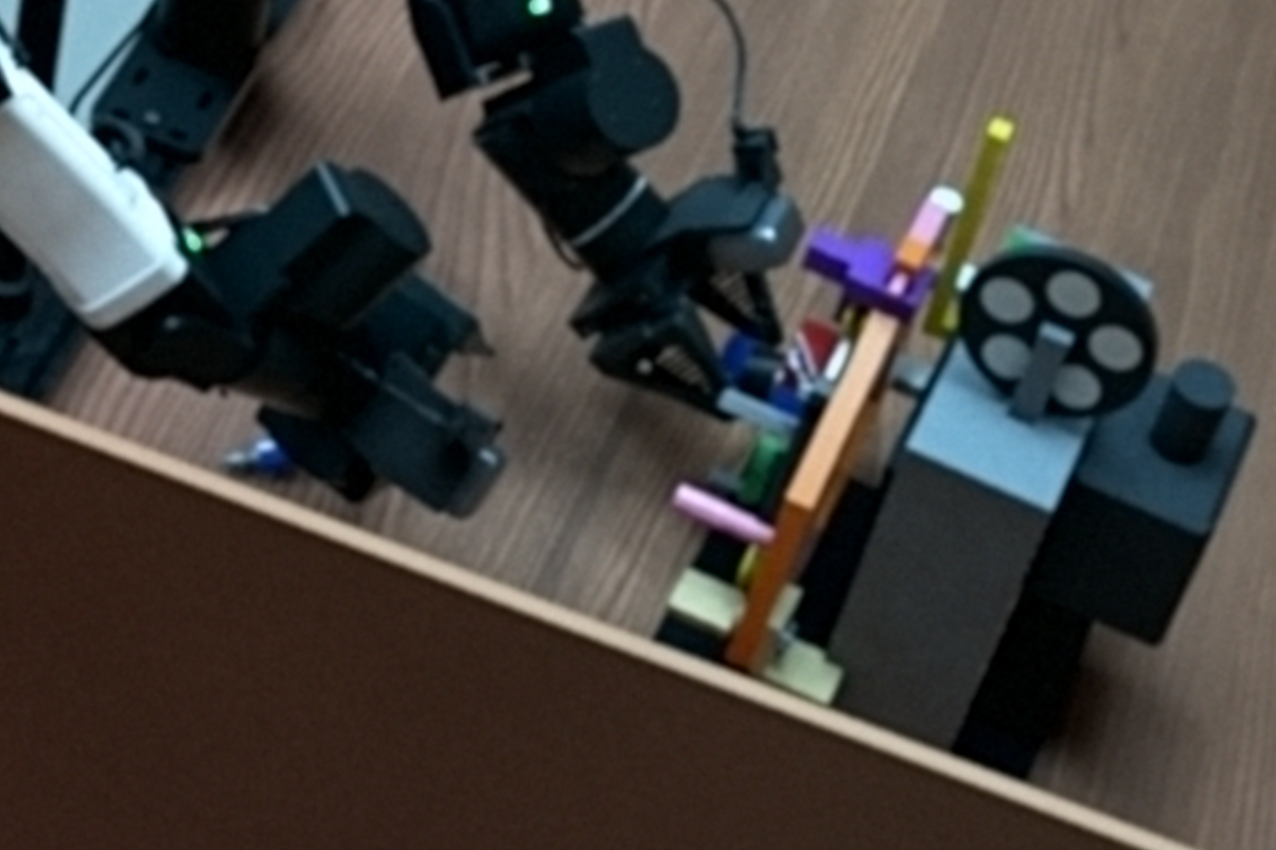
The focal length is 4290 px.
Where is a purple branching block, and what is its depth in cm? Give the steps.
Pixel: (844, 262)
Edge pixels: (801, 263), (915, 315)
Size in pixels = √((915 − 801)² + (315 − 263)²) = 125 px
Real size ≈ 6.6 cm
Distance from the camera = focal length × real size ÷ size in pixels = 4290 × 6.6 ÷ 125 = 226.5 cm
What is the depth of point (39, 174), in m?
1.943
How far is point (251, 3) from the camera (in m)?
2.469
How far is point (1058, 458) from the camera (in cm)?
216.4
